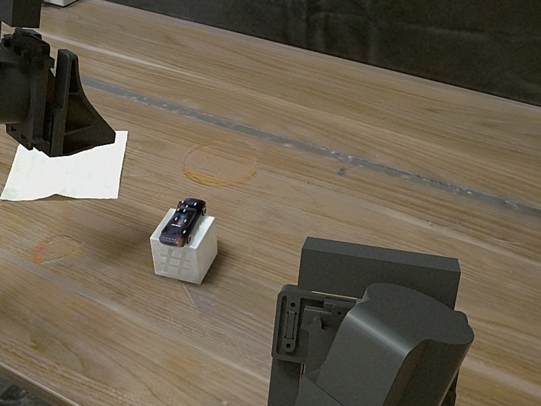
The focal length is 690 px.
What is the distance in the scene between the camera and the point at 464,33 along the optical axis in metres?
1.042

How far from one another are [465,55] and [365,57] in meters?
0.163

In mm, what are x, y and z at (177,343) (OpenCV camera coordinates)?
(-91, 138, 676)

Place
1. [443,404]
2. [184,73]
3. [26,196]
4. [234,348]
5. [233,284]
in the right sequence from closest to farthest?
1. [443,404]
2. [234,348]
3. [233,284]
4. [26,196]
5. [184,73]

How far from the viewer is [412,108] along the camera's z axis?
1.025 m

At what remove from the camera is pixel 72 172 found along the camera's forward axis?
89.6 centimetres

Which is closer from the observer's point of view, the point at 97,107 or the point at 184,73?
the point at 97,107

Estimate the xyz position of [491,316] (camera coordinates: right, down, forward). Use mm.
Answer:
(225, 116, 703)

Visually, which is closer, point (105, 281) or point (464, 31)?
point (105, 281)

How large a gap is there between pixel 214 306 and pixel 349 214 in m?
0.213

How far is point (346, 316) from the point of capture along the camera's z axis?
32.3 cm

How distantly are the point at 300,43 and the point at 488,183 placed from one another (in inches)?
17.65

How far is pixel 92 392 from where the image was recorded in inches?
24.83

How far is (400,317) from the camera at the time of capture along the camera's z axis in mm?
327

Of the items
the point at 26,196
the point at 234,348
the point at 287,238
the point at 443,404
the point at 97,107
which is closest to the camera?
the point at 443,404

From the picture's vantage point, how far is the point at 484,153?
36.75 inches

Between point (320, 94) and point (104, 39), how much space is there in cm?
41.3

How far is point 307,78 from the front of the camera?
3.602 ft

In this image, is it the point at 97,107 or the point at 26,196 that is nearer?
the point at 26,196

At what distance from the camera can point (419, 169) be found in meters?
0.904

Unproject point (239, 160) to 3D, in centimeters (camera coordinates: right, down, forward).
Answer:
(-4.1, -5.6, 92.0)

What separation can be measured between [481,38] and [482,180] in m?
0.265

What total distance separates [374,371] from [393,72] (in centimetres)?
86.4
